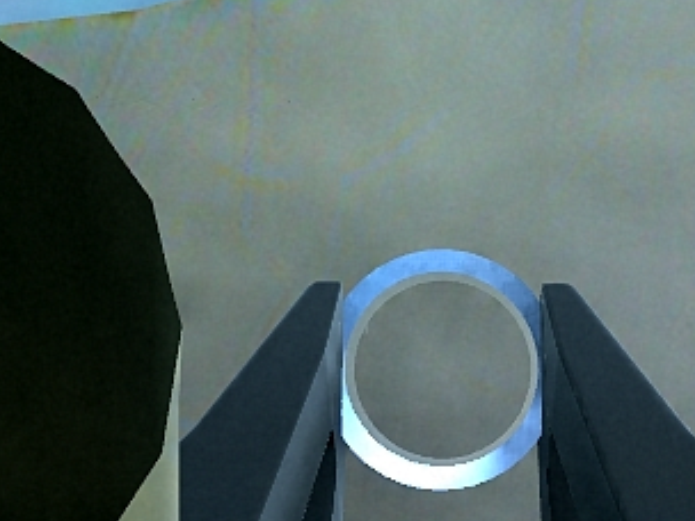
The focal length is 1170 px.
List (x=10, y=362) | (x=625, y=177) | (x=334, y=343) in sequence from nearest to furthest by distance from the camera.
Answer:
(x=10, y=362) → (x=334, y=343) → (x=625, y=177)

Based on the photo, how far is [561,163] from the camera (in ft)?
0.517

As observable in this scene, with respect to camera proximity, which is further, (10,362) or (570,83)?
(570,83)

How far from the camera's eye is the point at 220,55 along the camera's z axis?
16.5 cm

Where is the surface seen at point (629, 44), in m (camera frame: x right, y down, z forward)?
(0.039, -0.030, 0.158)

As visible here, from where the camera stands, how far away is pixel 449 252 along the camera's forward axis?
11.7cm

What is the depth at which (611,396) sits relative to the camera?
3.46 inches

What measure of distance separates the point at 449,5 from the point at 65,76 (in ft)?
0.179

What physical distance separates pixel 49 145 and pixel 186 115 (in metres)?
0.148

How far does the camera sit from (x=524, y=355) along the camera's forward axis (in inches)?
6.11

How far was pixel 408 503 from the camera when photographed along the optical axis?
0.155m

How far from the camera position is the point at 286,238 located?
0.161 m

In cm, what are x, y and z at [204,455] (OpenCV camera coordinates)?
(-1.0, 1.3, 8.1)

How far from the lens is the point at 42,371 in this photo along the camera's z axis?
0.023 metres

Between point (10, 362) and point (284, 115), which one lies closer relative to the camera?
point (10, 362)

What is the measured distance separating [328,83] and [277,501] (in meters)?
0.092
